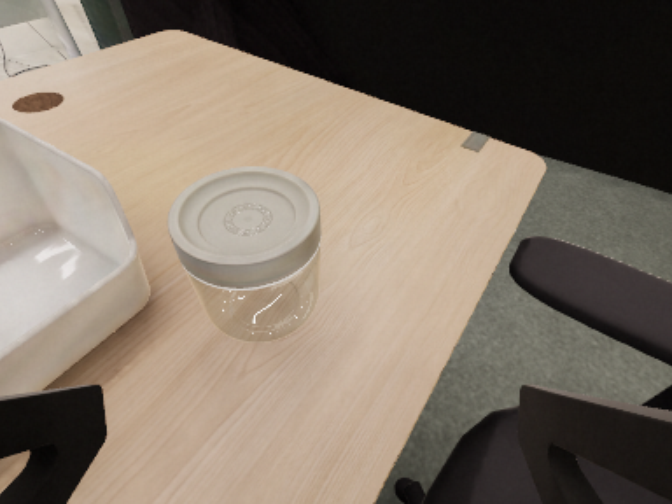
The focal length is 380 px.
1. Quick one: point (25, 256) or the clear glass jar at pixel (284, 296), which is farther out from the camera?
point (25, 256)
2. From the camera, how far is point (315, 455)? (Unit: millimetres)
206
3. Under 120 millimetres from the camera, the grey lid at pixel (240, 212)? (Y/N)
N
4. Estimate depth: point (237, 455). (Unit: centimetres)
20.7
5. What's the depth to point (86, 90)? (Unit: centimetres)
47.9
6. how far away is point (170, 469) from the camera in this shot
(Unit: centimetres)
20.3
